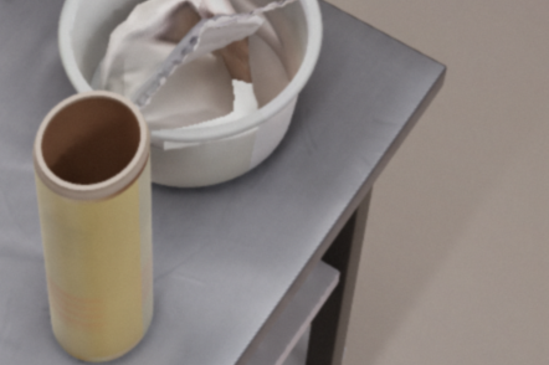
Operator: To grasp the yellow cylinder, what opening width is needed? Measure in meters. Answer in JSON.
Robot: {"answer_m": 0.09}
Operator: I want to know how far the crumpled bag is from the camera. Measure in meters. Answer in JSON.
Robot: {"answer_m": 1.88}
Operator: How far does the camera sit from the yellow cylinder? Measure in meters. Answer in JSON.
Robot: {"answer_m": 1.69}
